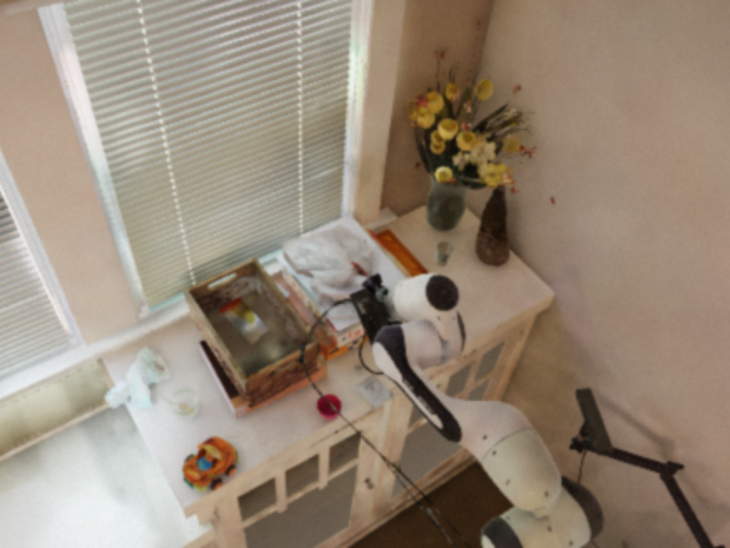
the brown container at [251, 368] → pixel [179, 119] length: 0.59 m
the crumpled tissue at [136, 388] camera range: 1.64 m
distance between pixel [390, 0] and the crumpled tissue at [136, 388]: 1.03 m
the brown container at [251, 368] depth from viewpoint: 1.65 m
